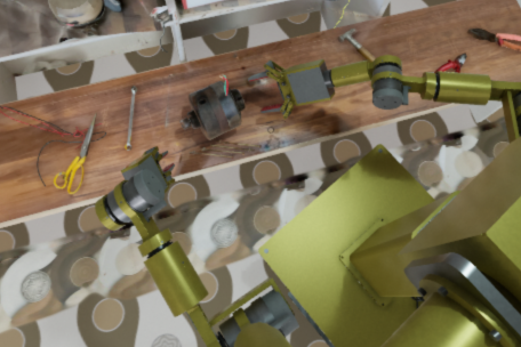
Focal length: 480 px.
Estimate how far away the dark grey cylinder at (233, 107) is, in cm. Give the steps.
Physical size ≈ 11.7 cm
Edges: (221, 81), (240, 123)
Size in the image = sqrt((240 - 221)^2 + (123 - 81)^2) = 46 px
Distance from the camera = focal length * physical size / size in the image = 480 * 11.7 / 46 = 122.1 cm
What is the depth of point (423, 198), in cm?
143.6
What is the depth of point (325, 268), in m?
1.348
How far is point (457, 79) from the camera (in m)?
1.005
